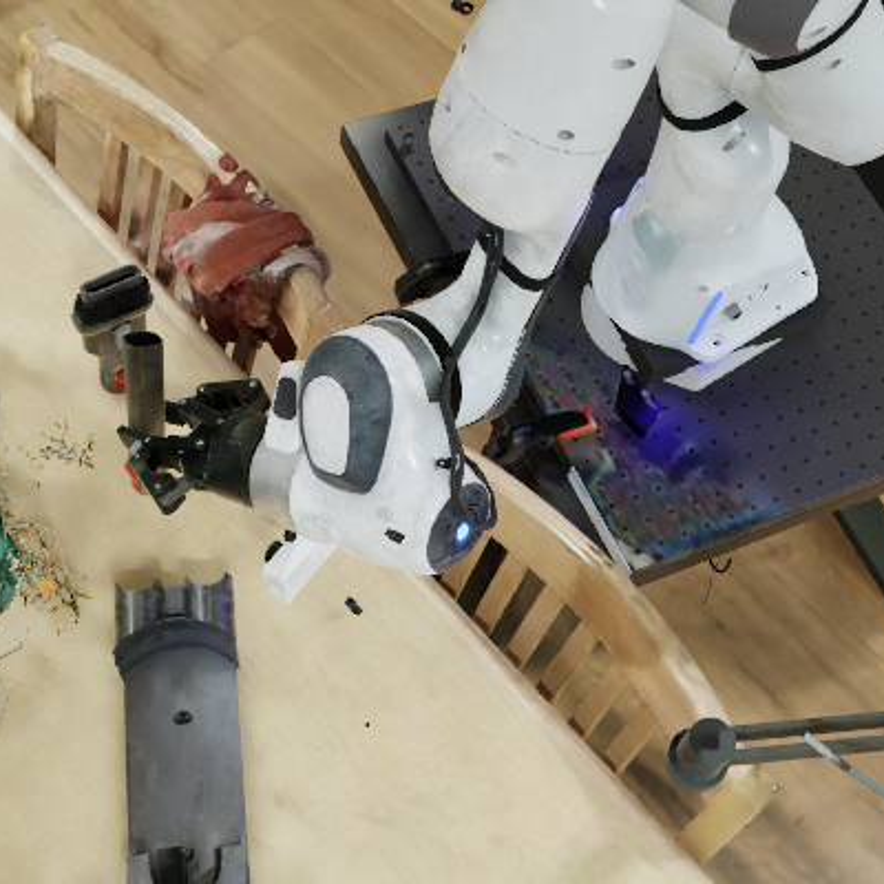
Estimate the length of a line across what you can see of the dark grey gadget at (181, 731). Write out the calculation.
Real span: about 9.6 cm
Edges: (126, 734), (240, 728)
Span in the image = sqrt((240 - 126)^2 + (734 - 728)^2) = 114 px
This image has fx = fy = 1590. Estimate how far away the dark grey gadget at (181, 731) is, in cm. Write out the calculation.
Distance = focal length * real span / span in the image = 1590 * 9.6 / 114 = 133.9 cm
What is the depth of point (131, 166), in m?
2.575
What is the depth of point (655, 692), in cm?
135.6
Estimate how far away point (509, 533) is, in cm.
141.3
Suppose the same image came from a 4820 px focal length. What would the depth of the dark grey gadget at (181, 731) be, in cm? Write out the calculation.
Distance = focal length * real span / span in the image = 4820 * 9.6 / 114 = 405.9 cm
